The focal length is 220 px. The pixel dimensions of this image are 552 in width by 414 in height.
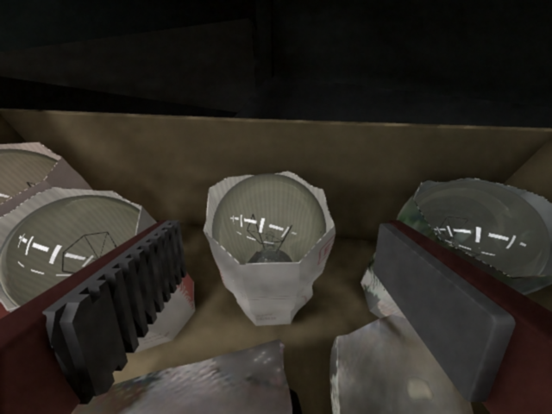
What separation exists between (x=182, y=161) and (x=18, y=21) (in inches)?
3.54

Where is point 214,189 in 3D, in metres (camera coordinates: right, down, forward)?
(-0.025, -0.007, 0.092)

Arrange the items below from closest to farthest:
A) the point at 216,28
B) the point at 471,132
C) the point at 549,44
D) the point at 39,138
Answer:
the point at 471,132 < the point at 39,138 < the point at 549,44 < the point at 216,28

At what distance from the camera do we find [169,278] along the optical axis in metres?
0.067

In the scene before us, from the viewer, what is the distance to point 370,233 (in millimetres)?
163

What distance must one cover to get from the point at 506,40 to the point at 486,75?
1.58 inches

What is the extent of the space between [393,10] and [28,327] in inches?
16.49

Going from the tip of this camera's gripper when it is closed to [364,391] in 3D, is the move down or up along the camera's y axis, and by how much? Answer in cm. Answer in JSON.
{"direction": "down", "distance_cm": 5.2}

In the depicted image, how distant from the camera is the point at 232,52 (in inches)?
15.10

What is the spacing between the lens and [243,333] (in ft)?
0.425

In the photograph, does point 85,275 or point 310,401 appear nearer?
point 85,275

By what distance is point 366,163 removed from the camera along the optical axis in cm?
11.8

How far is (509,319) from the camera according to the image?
0.034m

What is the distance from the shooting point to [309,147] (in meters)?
0.115

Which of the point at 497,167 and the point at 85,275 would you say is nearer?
the point at 85,275

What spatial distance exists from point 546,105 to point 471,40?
0.149 meters

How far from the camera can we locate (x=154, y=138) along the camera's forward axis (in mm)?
122

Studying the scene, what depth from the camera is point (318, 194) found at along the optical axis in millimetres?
98

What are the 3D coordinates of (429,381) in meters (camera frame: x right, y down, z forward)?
(0.052, 0.059, 0.076)

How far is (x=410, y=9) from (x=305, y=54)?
0.142 meters

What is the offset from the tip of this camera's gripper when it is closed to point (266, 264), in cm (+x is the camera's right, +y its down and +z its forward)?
(-0.4, 0.5, -0.4)

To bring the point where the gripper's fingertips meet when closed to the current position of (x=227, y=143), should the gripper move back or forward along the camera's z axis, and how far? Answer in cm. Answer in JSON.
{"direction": "forward", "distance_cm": 4.3}

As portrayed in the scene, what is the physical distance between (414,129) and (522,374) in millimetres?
95

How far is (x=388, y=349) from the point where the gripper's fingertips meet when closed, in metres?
0.056

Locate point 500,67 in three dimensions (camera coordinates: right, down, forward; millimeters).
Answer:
(301, -186, 301)

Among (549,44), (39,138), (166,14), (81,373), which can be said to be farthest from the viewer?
(549,44)

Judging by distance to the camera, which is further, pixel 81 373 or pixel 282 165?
pixel 282 165
